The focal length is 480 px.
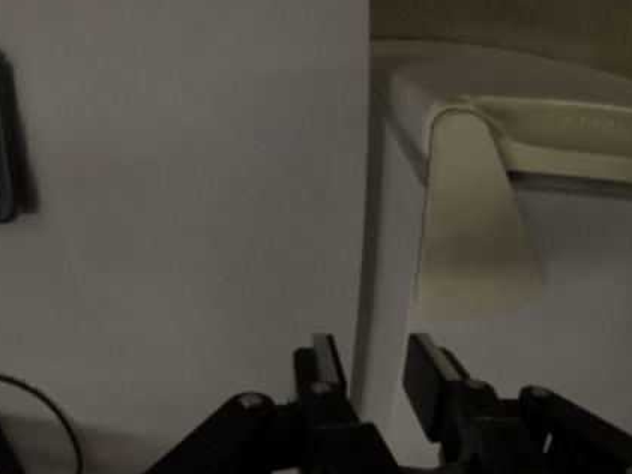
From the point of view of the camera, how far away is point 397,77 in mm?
352

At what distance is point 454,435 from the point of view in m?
0.12

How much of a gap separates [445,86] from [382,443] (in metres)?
0.23

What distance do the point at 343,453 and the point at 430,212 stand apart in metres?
0.16

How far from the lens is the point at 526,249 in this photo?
0.23 metres

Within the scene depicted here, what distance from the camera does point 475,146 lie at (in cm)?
21.2

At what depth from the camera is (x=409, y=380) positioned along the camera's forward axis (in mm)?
158

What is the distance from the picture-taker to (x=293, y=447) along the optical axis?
0.361 ft

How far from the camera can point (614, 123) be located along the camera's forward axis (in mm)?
243

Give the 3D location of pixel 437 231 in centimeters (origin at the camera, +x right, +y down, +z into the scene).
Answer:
(6.0, -0.3, 23.1)

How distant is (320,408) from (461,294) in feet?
0.52

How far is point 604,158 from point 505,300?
95 mm

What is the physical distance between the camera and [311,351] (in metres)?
0.15

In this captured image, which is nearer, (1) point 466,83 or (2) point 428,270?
(2) point 428,270

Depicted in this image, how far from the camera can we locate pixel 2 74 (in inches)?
12.57

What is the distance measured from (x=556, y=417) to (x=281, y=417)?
7.2cm

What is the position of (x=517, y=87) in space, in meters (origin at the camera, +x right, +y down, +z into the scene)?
(0.123, -0.091, 0.265)

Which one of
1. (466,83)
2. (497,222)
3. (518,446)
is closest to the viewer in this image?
(518,446)

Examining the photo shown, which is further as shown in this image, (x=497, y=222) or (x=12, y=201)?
(x=12, y=201)

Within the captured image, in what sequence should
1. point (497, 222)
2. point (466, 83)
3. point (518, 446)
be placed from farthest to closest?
1. point (466, 83)
2. point (497, 222)
3. point (518, 446)

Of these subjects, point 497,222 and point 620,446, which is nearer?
point 620,446

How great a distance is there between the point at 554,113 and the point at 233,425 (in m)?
0.24

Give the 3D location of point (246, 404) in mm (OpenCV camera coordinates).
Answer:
(-16, 40, 109)
